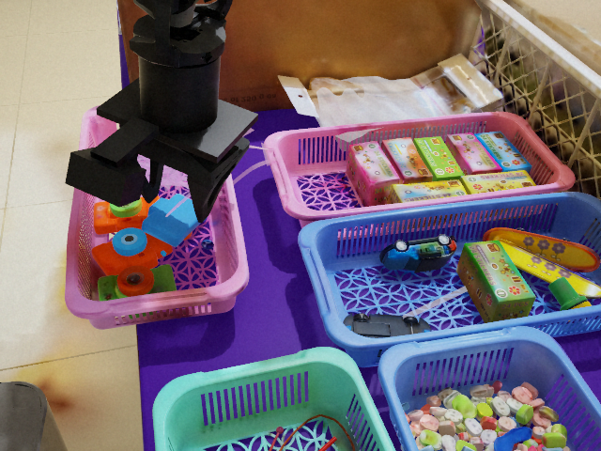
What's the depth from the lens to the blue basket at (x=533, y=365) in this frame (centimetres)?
roughly 42.8 cm
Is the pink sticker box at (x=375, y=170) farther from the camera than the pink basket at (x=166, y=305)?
yep
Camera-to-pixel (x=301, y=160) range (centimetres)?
roughly 61.5 cm
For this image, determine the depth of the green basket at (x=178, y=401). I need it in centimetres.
roughly 37.3 cm
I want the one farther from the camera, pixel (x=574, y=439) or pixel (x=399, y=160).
pixel (x=399, y=160)
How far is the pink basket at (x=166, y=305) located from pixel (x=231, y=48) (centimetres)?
roughly 32.7 cm
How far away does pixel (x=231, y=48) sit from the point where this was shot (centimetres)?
roughly 64.4 cm
